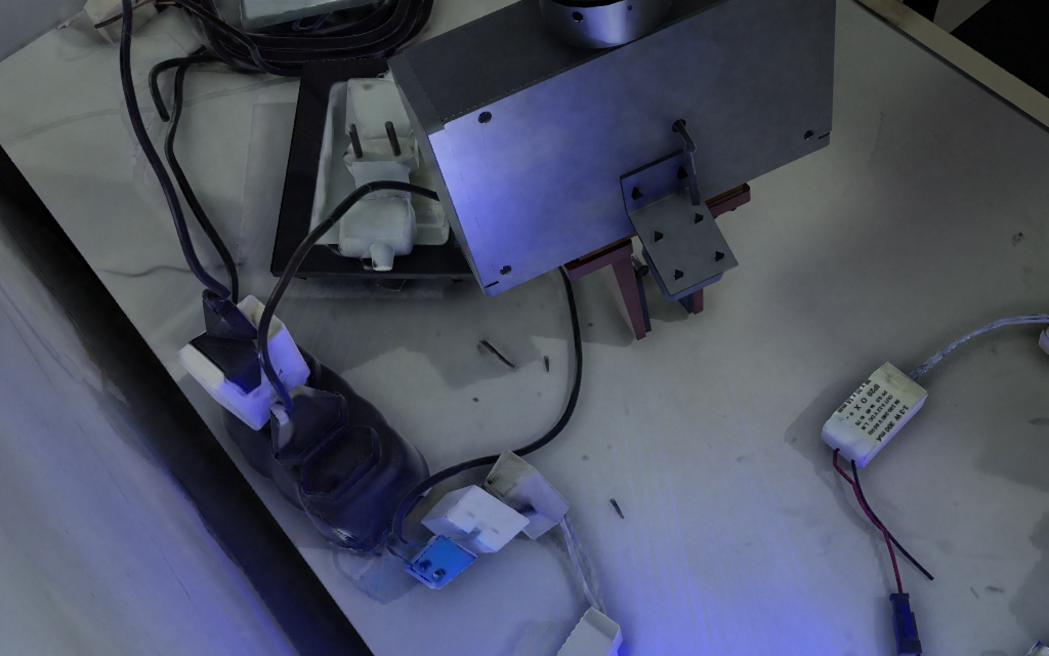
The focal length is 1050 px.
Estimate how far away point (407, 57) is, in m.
0.348
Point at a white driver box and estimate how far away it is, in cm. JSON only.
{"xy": [863, 420], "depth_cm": 41.3}
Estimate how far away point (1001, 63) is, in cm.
93.8
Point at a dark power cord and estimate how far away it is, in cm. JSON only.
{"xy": [193, 261], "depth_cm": 34.6}
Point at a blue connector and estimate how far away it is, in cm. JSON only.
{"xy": [449, 560], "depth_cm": 39.8}
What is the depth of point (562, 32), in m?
0.332
